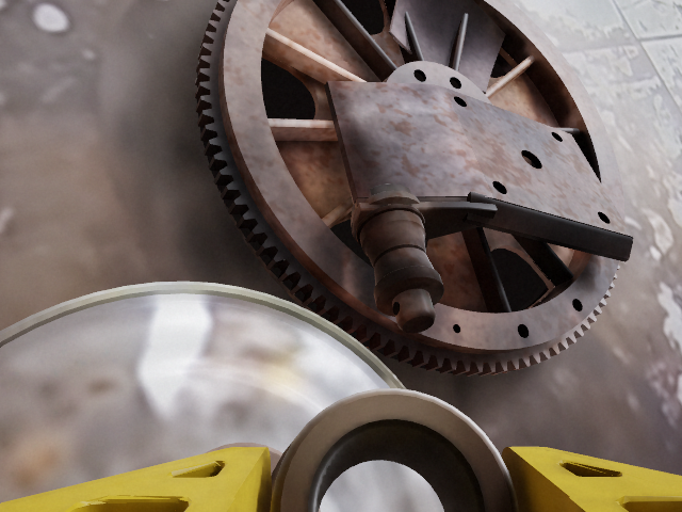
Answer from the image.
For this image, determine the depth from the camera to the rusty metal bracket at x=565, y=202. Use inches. ~15 in
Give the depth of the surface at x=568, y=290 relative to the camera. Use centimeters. ~38 cm
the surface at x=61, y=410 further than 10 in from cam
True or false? false
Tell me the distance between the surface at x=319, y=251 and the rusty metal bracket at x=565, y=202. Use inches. ~7 in
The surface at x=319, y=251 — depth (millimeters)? ~313 mm
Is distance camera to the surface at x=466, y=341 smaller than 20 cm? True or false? false
